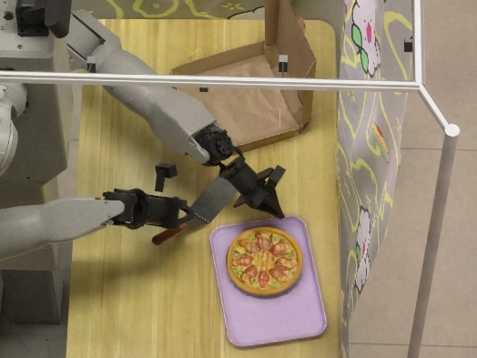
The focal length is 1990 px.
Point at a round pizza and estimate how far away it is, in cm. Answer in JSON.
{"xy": [262, 251], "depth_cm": 440.4}
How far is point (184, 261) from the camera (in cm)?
441.3
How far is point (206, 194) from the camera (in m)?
4.498
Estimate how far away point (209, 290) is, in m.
4.376
